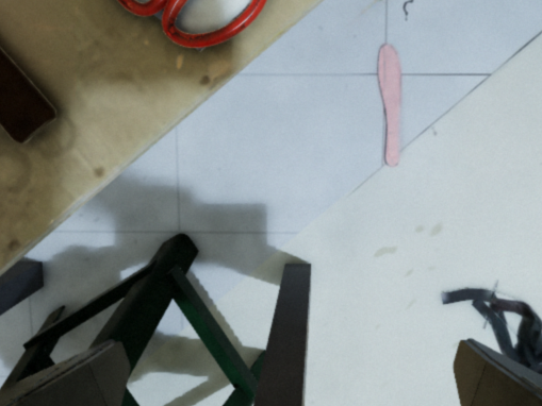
[request] If the end effector travels 10 cm straight along where it's pointed, does it stop short of the brown wooden handled hammer @ (x=9, y=95)? Answer yes or no.
[reply] yes
[request] How far in the gripper's pointing direction does the spot at (x=11, y=63) lie beyond the fingertips?
[reply] 28.5 cm
[request] How much lateral travel brings the tool tip in line with the brown wooden handled hammer @ (x=9, y=95)?
[reply] left: 21.3 cm
[request] Tell me the sideways offset of the spot at (x=11, y=63) relative to the end effector.
[reply] left: 21.4 cm
